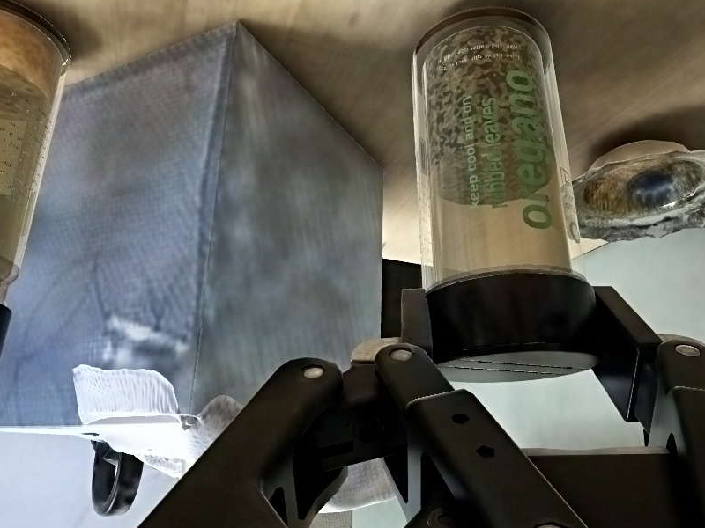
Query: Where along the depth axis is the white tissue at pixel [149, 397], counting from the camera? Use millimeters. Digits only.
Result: 153
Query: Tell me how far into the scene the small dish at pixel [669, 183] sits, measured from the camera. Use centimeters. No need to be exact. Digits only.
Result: 28
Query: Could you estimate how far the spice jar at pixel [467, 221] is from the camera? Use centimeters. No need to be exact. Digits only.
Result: 15
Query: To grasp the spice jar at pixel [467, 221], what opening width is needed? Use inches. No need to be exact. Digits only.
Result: 2
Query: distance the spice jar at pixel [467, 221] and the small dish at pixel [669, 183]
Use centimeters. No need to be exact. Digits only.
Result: 18
